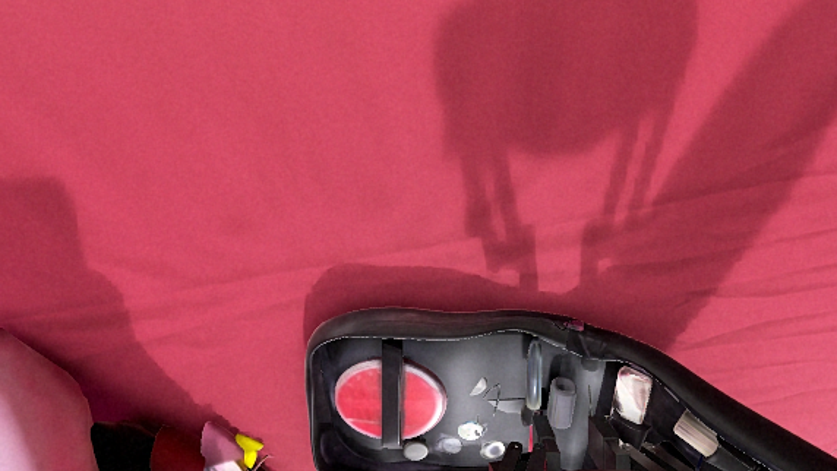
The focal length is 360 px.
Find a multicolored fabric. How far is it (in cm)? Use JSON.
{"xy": [229, 467], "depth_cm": 20.4}
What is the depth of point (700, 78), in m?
0.136
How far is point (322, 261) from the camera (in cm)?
16.3
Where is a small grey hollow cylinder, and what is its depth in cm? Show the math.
Position in the image: (562, 414)
Endpoints: (558, 428), (565, 377)
Size in the image = sqrt((565 - 558)^2 + (428 - 377)^2) = 51 px
True size: about 2.7 cm
Depth = focal length * true size / size in the image = 360 * 2.7 / 51 = 19.1 cm
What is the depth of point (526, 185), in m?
0.151
